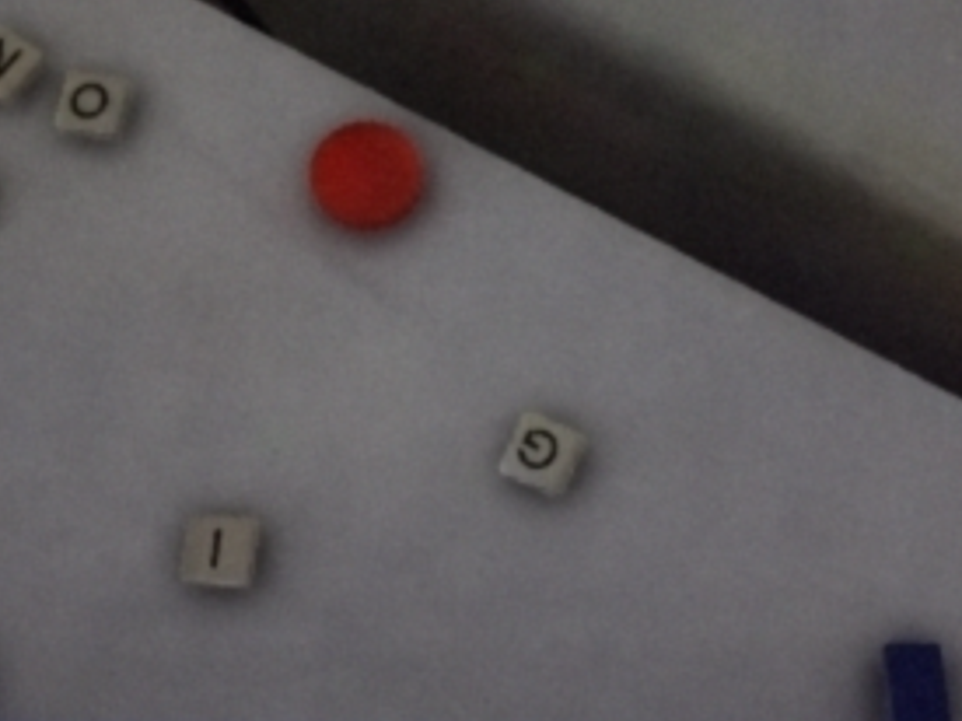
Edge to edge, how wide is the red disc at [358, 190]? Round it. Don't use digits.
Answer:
Three centimetres
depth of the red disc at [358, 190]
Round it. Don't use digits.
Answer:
Thirty-eight centimetres
